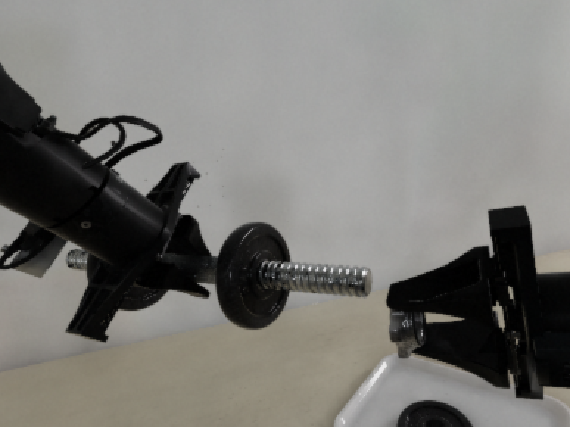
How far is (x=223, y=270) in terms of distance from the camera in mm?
247

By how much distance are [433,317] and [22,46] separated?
925 millimetres

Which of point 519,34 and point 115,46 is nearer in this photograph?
point 115,46

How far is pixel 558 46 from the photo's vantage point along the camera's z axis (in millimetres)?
782

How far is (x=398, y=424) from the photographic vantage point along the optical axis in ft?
1.221

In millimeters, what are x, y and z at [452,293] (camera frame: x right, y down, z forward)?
(106, 51, 184)

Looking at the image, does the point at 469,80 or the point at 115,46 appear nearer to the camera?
the point at 115,46

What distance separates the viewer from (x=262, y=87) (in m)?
0.712

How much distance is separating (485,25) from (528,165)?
384 millimetres

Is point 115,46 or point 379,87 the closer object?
point 115,46

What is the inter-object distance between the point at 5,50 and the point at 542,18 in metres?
1.170

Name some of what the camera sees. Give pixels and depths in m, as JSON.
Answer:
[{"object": "silver star nut", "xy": [413, 337], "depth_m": 0.212}, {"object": "silver dumbbell bar", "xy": [351, 284], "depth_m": 0.229}]

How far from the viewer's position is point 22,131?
0.206m

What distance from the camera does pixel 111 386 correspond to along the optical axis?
60.4 cm

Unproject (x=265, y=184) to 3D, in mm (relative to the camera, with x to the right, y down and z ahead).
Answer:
(-33, -61, 741)

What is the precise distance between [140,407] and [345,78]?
0.741 m

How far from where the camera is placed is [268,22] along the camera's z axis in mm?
697

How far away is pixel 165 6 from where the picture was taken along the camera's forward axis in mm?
674
